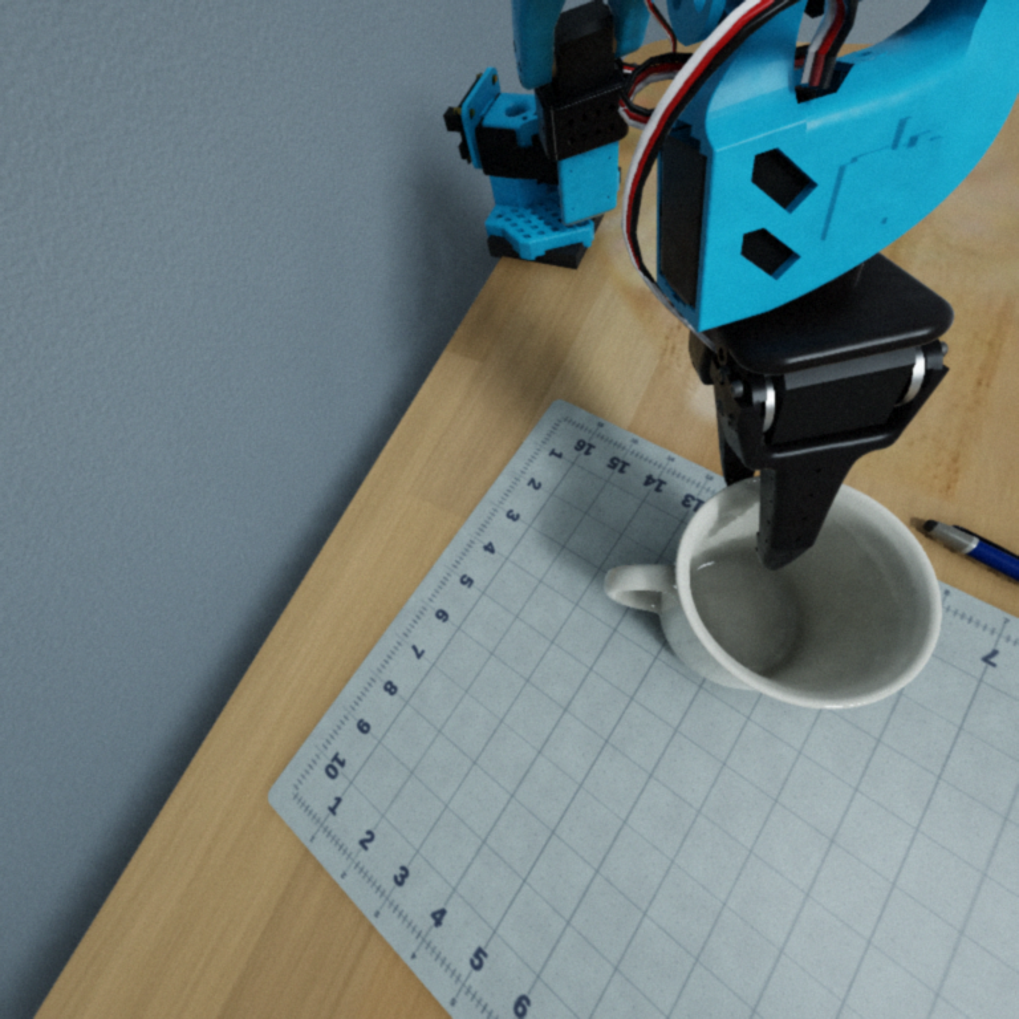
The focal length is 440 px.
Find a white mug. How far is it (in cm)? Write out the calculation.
Location: (849, 616)
Edges: (712, 680), (872, 498)
Size in the image = sqrt((872 - 712)^2 + (680 - 498)^2) = 242 px
Actual size ≈ 9.3 cm
Depth = focal length * actual size / size in the image = 440 * 9.3 / 242 = 16.9 cm
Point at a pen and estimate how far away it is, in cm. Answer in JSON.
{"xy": [997, 553], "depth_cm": 22.2}
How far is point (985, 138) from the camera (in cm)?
8.9
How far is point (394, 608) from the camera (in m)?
0.282
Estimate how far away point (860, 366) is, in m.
0.107
